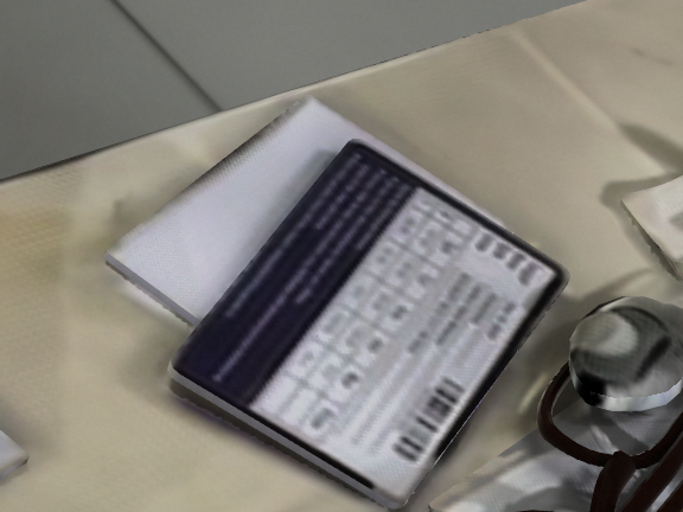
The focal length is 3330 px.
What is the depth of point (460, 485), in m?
0.636
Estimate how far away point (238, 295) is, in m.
0.649
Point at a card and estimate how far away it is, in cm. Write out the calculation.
Location: (327, 362)
Edge pixels: (263, 245), (478, 403)
Span in pixels = √((478 - 263)² + (403 - 245)²) = 267 px
Physical span ≈ 5.4 cm
Depth = focal length · physical span / span in pixels = 3330 · 5.4 / 267 = 67.3 cm
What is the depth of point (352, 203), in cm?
68.0
